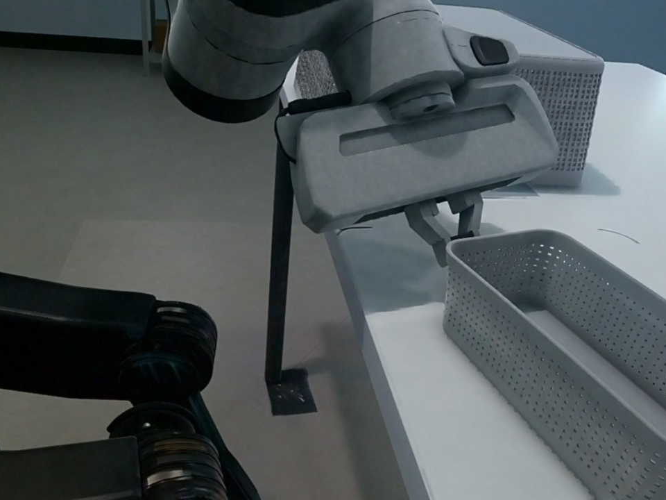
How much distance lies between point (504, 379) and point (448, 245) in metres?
0.087

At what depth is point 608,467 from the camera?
0.925ft

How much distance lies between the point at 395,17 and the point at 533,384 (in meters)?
0.248

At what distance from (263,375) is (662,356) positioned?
1.162 metres

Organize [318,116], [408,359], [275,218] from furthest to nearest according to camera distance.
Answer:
[275,218], [318,116], [408,359]

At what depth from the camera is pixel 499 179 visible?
426 millimetres

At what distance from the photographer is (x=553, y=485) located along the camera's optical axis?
295 millimetres

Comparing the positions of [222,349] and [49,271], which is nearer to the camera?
[222,349]

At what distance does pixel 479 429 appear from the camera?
1.054ft

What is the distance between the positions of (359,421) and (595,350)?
1.005m

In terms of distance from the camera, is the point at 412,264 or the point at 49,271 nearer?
the point at 412,264

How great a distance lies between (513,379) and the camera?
33.4 centimetres

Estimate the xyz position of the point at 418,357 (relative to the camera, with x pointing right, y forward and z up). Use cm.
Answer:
(5.2, 36.7, -6.6)

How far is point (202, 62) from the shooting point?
423mm

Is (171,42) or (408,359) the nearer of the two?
(408,359)

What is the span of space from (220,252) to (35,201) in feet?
2.372

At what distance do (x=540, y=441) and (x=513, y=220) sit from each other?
0.271 metres

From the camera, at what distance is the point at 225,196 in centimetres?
223.4

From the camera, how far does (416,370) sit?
35.7 cm

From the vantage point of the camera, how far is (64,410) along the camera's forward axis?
1261mm

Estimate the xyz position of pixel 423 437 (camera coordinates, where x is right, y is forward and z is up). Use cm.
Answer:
(4.7, 31.2, -9.8)

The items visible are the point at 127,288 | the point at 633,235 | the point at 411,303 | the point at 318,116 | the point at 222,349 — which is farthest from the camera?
the point at 127,288

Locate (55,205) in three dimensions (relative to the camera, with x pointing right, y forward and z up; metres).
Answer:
(-0.970, 2.037, 0.157)
